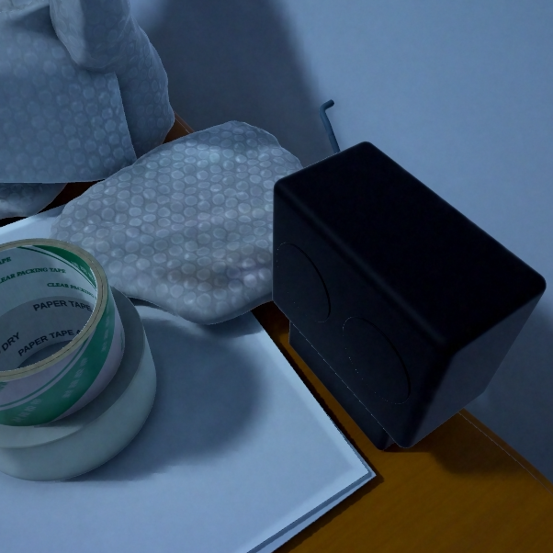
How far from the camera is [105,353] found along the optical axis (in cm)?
28.6

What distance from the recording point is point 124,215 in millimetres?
407

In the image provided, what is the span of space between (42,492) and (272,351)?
15.3cm

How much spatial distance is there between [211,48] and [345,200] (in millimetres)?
451

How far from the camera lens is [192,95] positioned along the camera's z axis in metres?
0.760

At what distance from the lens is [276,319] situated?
0.397m

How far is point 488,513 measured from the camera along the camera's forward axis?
316 millimetres

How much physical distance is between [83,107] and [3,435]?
242mm

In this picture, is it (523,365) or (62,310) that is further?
(523,365)

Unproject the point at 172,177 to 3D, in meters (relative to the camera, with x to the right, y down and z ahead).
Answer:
(-0.079, -0.075, 0.433)

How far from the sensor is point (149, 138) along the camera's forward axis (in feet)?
1.574

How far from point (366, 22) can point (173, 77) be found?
0.426 metres

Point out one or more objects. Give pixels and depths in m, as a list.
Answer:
- clear tape roll [65,384]: 0.271 m
- small black speaker [400,321]: 0.244 m

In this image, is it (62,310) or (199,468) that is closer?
(199,468)

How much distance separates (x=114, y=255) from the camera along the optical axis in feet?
1.249

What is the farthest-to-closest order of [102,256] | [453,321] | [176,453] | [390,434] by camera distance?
[102,256]
[176,453]
[390,434]
[453,321]

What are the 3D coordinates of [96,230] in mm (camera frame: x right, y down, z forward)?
(-123, -32, 393)

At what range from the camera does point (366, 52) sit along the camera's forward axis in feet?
1.452
